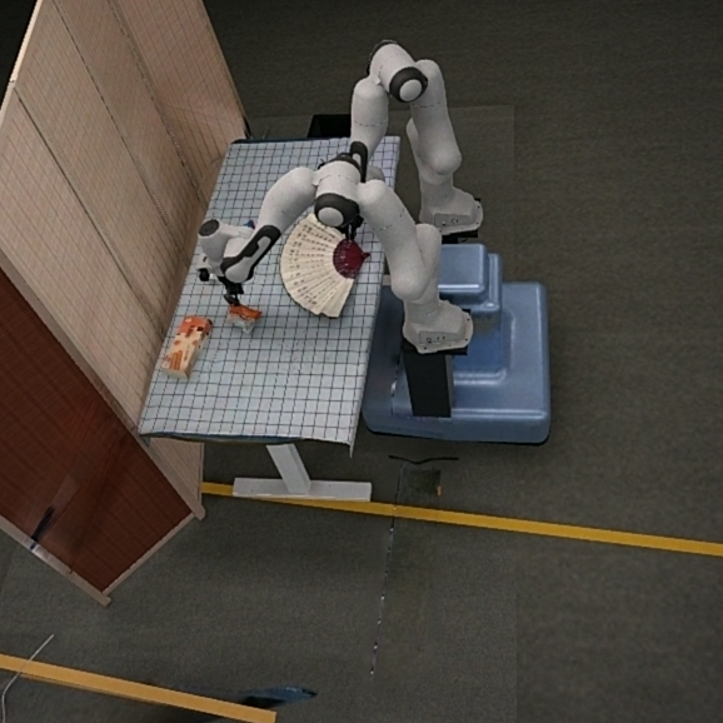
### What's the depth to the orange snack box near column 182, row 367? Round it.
8 ft

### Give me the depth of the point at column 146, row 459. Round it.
9 ft

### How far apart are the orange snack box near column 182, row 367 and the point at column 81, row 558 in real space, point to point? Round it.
3 ft

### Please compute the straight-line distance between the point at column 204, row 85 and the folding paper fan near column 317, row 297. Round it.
5 ft

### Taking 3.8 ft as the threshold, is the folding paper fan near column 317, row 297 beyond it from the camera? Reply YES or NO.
YES

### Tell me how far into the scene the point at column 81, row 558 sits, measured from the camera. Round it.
9 ft

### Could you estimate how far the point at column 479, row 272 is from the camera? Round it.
9 ft

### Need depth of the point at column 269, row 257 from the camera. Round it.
9 ft

